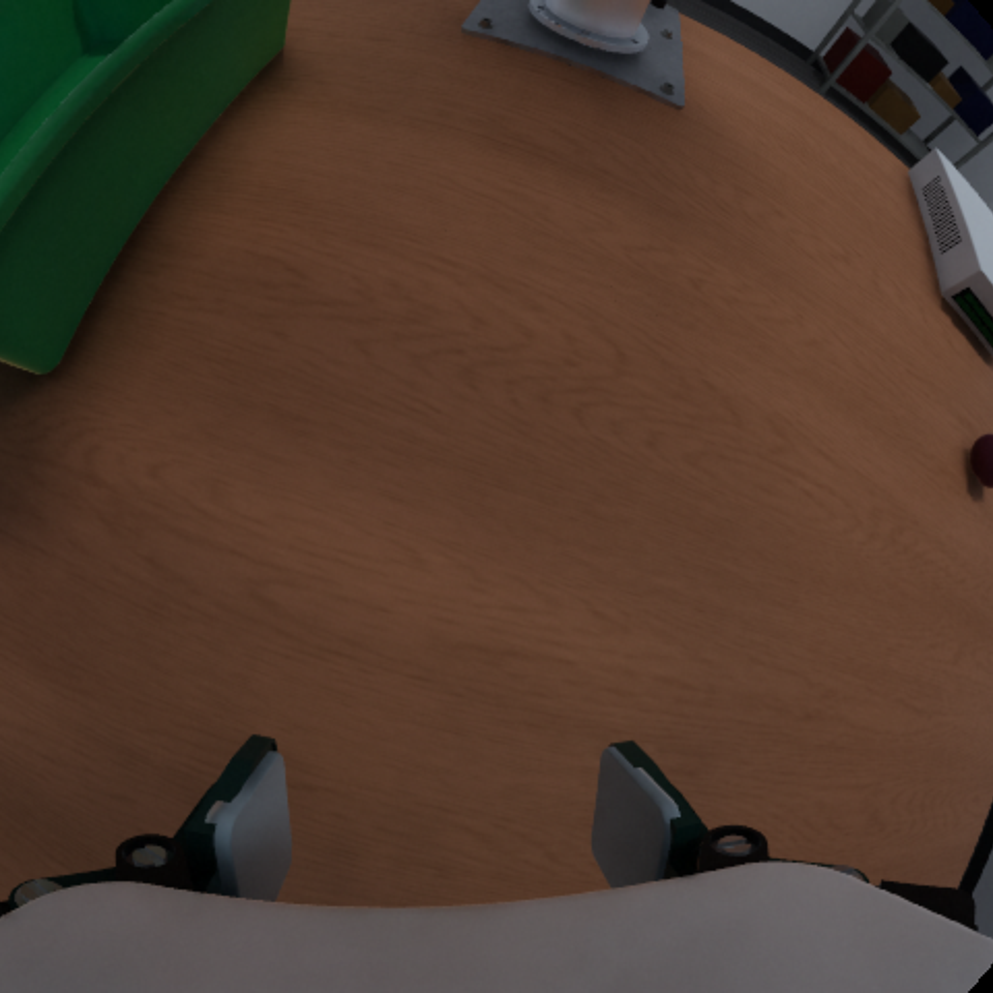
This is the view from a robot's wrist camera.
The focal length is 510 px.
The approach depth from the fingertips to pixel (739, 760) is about 14.2 centimeters.
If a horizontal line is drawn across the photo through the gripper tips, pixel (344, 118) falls above it.
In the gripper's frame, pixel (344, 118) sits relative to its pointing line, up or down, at 36.9 centimeters up.
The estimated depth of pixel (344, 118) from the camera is 29.9 centimeters.
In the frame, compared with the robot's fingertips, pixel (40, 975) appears lower.
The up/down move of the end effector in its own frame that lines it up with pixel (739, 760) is 7.9 centimeters down.
